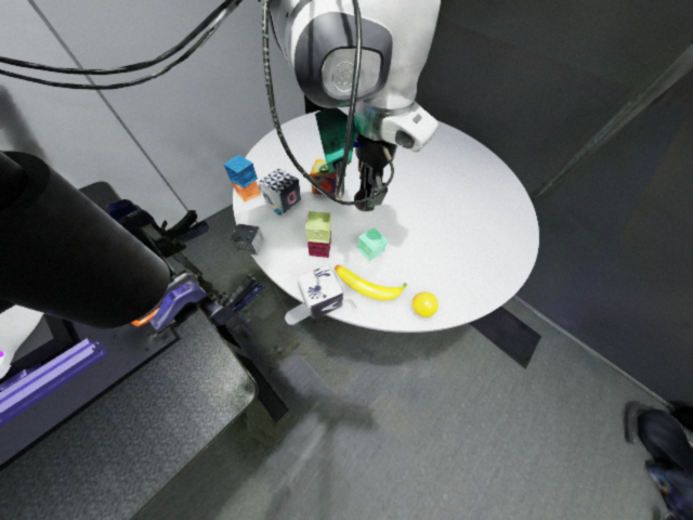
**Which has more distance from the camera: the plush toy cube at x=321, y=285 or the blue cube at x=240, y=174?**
the blue cube

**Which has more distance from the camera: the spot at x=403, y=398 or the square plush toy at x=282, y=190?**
the spot at x=403, y=398

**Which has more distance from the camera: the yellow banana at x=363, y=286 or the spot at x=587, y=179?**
the spot at x=587, y=179

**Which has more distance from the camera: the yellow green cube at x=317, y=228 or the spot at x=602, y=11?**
the spot at x=602, y=11

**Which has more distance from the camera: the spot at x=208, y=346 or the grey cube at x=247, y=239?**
the grey cube at x=247, y=239

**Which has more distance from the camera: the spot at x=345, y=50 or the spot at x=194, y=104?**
the spot at x=194, y=104

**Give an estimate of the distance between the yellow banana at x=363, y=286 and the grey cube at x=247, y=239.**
305mm

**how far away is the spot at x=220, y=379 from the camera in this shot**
333mm

